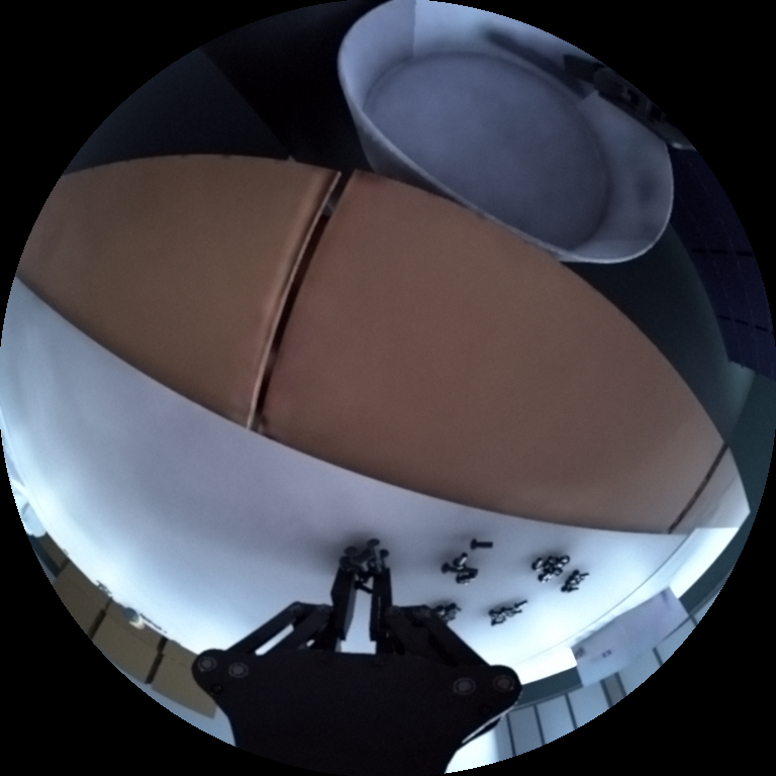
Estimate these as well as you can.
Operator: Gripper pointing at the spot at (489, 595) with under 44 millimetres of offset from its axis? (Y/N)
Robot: N.
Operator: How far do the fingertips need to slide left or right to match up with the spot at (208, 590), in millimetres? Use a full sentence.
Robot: The side offset from the fingertips to the spot at (208, 590) works out to 124 millimetres to the left.
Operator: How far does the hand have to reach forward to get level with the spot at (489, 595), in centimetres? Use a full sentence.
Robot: Along the gripper's pointing direction, the spot at (489, 595) lies ahead of the fingertips by 1.2 centimetres.
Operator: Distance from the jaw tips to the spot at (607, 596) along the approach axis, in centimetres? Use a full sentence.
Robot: Looking down the gripper's axis, the fingertips are behind the spot at (607, 596) by 4.4 centimetres.
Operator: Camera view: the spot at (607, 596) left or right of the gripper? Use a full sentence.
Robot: Compared with the jaws, the spot at (607, 596) is off to the right.
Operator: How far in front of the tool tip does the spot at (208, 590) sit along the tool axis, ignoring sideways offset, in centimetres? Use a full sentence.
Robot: To be level with the spot at (208, 590), the gripper must still advance 2.3 centimetres.
